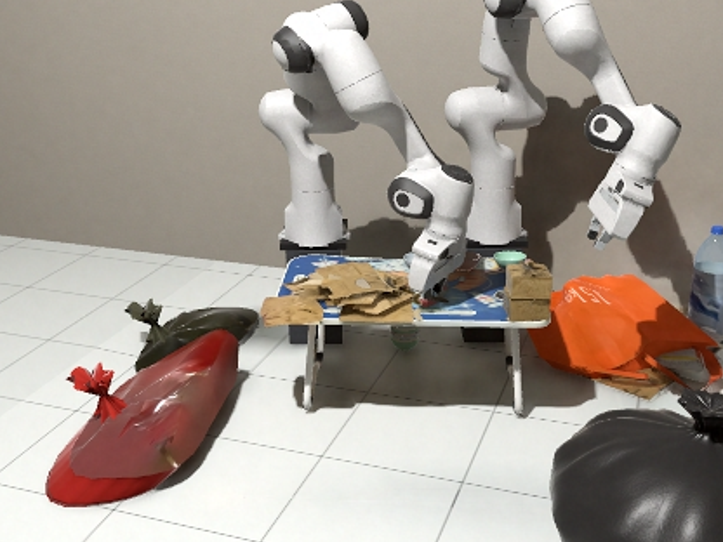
**When you look at this picture and think about how far things are from the camera, which would you say is nearer, the clear water bottle @ (706, 301) or the red sack @ (159, 400)?**
The red sack

**Depth estimate for the orange tote bag @ (635, 318), please.**
7.7 ft

**Work out whether point (237, 39) or the brown box @ (515, 306) is the more distant one.**
Point (237, 39)

**How far does the camera sit from point (417, 386)?**
7.4 ft

**Estimate depth: point (21, 224).**
10.9 ft

**Point (343, 6) vs point (682, 115), which is nearer the lens?**
Point (343, 6)

